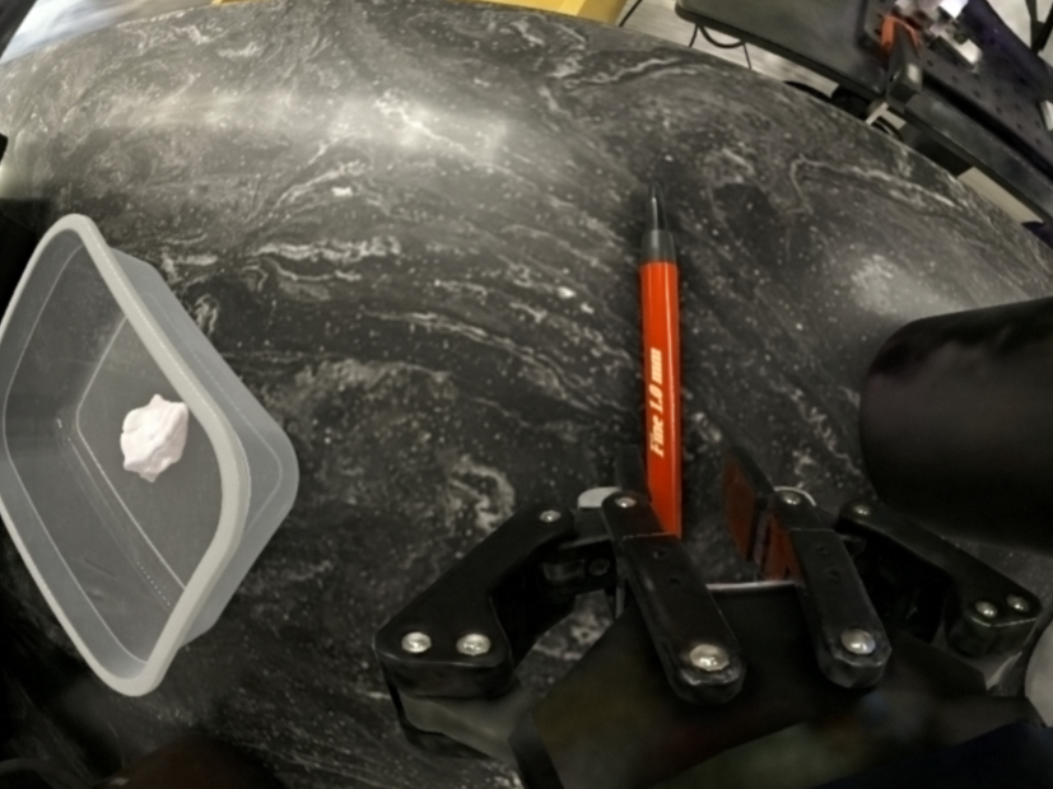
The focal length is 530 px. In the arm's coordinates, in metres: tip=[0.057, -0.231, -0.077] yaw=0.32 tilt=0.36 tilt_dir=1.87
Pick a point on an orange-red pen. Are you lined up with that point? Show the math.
Orange-red pen: pixel (665, 420)
Where the gripper would land: (671, 468)
Offset right in the picture ≈ -0.003 m
Offset up in the picture ≈ 0.018 m
Picture right, in the arm's axes = (cos(yaw), sin(yaw)) = (cos(0.32), sin(0.32)) = (0.949, 0.315)
Picture up, in the arm's axes = (-sin(yaw), cos(yaw)) = (-0.315, 0.949)
Move = offset right · picture right + offset up · picture up = -0.003 · (0.949, 0.315) + 0.018 · (-0.315, 0.949) = (-0.009, 0.016) m
Goal = tip + move = (0.057, -0.231) + (-0.009, 0.016) = (0.048, -0.215) m
Length of the move = √((-0.009)² + 0.016²) = 0.018 m
Lined up (within 0.02 m)? 0.018 < 0.02, so yes
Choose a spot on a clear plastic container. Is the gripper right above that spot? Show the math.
Clear plastic container: pixel (99, 517)
Where the gripper would land: (671, 468)
Offset right in the picture ≈ -0.282 m
Offset up in the picture ≈ -0.025 m
Picture right, in the arm's axes = (cos(yaw), sin(yaw)) = (cos(0.32), sin(0.32)) = (0.949, 0.315)
Picture up, in the arm's axes = (-sin(yaw), cos(yaw)) = (-0.315, 0.949)
Move = offset right · picture right + offset up · picture up = -0.282 · (0.949, 0.315) + (-0.025) · (-0.315, 0.949) = (-0.260, -0.113) m
Goal = tip + move = (0.057, -0.231) + (-0.260, -0.113) = (-0.203, -0.344) m
Length of the move = √((-0.260)² + (-0.113)²) = 0.283 m
Lined up (within 0.02 m)? 0.283 ≥ 0.02, so no
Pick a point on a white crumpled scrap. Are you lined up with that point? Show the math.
White crumpled scrap: pixel (147, 440)
Where the gripper would land: (671, 468)
Offset right in the picture ≈ -0.225 m
Offset up in the picture ≈ 0.014 m
Picture right, in the arm's axes = (cos(yaw), sin(yaw)) = (cos(0.32), sin(0.32)) = (0.949, 0.315)
Picture up, in the arm's axes = (-sin(yaw), cos(yaw)) = (-0.315, 0.949)
Move = offset right · picture right + offset up · picture up = -0.225 · (0.949, 0.315) + 0.014 · (-0.315, 0.949) = (-0.218, -0.058) m
Goal = tip + move = (0.057, -0.231) + (-0.218, -0.058) = (-0.161, -0.289) m
Length of the move = √((-0.218)² + (-0.058)²) = 0.226 m
Lined up (within 0.02 m)? 0.226 ≥ 0.02, so no
